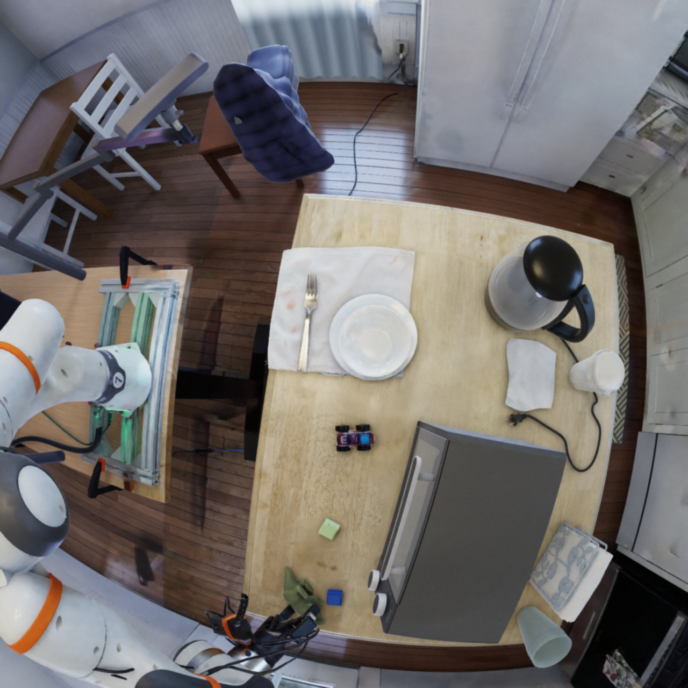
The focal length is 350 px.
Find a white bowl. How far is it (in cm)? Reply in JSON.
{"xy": [385, 338], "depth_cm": 69.5}
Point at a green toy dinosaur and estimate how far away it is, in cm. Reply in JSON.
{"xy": [292, 595], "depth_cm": 60.1}
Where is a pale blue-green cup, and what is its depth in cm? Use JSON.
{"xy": [536, 619], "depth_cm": 50.6}
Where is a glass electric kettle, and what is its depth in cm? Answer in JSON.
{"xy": [550, 266], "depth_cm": 47.2}
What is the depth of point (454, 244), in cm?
71.9
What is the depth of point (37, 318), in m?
0.394
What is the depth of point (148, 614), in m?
1.391
